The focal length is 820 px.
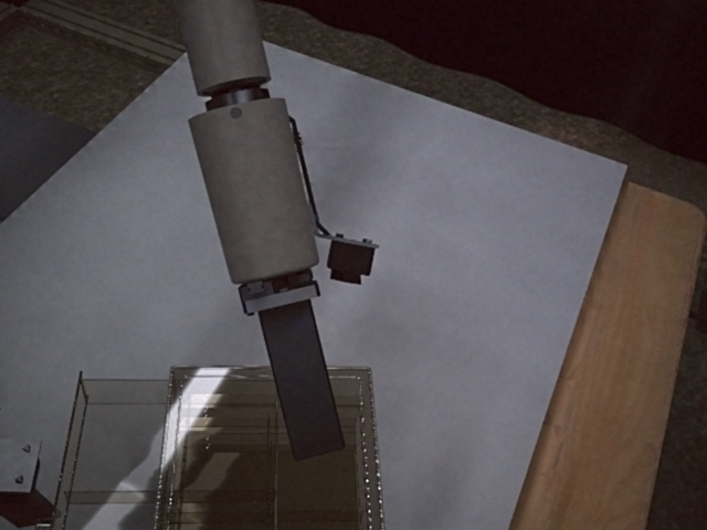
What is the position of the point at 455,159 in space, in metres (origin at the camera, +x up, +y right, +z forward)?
(0.110, 0.106, 0.850)

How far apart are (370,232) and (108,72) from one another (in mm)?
1270

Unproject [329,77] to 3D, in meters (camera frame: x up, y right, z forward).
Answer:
(0.212, -0.027, 0.923)

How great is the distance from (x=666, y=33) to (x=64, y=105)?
1270 millimetres

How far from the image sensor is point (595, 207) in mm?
822

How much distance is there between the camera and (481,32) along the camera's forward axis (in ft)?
6.151

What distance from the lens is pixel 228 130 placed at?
0.379 m

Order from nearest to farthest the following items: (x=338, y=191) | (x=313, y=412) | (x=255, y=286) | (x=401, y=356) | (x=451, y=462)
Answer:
(x=255, y=286)
(x=313, y=412)
(x=451, y=462)
(x=401, y=356)
(x=338, y=191)

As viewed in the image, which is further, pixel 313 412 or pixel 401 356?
pixel 401 356

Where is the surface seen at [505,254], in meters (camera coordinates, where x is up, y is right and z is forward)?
(0.010, 0.143, 0.766)

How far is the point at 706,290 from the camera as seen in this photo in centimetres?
156.1

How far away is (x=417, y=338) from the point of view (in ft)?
2.268

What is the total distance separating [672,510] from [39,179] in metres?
1.041

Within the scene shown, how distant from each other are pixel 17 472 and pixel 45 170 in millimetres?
784

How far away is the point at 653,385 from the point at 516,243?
178 mm

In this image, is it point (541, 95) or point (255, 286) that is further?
point (541, 95)

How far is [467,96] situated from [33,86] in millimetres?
969

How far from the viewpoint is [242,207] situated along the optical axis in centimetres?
38.2

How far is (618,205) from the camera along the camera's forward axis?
0.853 metres

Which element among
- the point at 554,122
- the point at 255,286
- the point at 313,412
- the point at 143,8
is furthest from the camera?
the point at 143,8

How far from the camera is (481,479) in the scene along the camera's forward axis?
610 mm

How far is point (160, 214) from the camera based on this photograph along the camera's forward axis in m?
0.758

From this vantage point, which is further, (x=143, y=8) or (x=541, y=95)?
(x=143, y=8)
